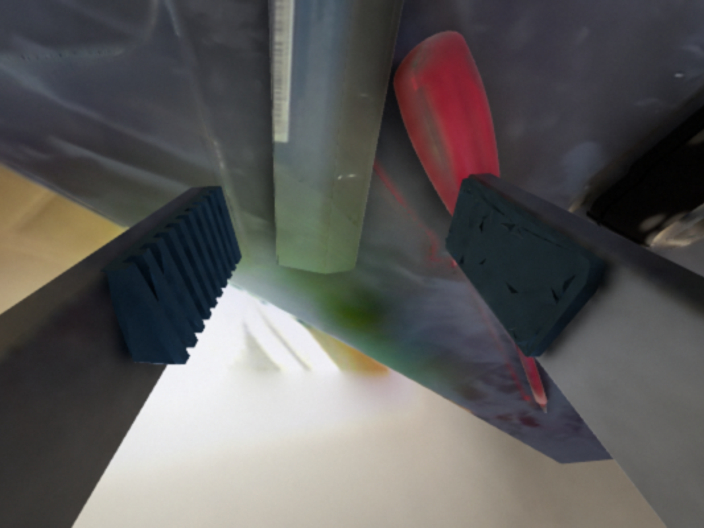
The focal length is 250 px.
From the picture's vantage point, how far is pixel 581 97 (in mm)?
110

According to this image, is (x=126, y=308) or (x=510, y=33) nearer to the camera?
(x=126, y=308)

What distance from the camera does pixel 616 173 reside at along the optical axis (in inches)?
4.89

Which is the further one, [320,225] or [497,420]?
[497,420]

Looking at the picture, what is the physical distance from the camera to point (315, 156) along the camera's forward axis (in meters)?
0.109

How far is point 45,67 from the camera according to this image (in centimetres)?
11.4

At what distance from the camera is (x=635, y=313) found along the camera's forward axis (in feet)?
0.117

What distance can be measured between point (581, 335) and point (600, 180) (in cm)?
12.2

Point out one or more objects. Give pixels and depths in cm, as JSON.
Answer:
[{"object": "red handled long screwdriver", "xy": [448, 100], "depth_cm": 8.9}, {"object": "laptop battery", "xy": [317, 135], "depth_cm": 10.4}]

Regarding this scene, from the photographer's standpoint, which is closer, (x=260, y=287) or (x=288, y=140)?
(x=288, y=140)

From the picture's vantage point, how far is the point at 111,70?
0.113 meters

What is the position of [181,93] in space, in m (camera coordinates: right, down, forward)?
(-0.087, -0.086, 0.117)

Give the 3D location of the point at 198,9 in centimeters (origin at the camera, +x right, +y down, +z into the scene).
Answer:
(-6.7, -10.9, 10.0)

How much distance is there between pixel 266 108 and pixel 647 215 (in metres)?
0.163

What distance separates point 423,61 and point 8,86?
0.725ft

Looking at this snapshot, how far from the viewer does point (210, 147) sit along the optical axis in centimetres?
12.9

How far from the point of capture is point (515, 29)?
0.100 m

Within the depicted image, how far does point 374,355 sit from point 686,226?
17.0 centimetres
